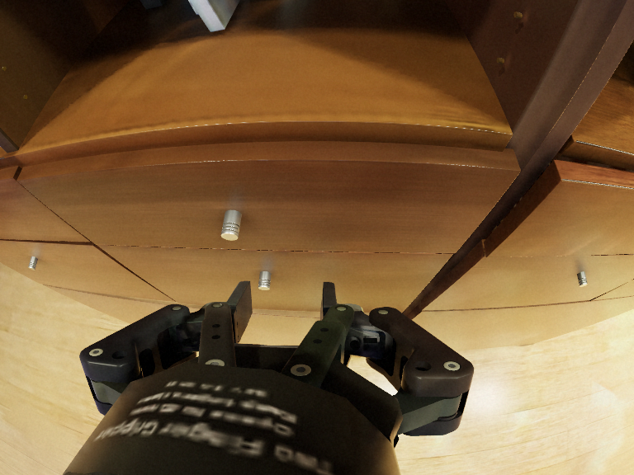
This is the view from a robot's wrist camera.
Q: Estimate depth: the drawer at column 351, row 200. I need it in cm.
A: That's 19.8 cm.
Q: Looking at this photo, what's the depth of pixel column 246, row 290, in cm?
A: Approximately 17.6 cm.
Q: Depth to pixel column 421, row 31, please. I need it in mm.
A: It's 194 mm away.
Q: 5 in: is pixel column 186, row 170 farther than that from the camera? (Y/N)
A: Y
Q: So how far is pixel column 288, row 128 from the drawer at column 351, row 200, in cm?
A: That's roughly 6.2 cm.
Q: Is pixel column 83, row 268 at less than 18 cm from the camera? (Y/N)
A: N
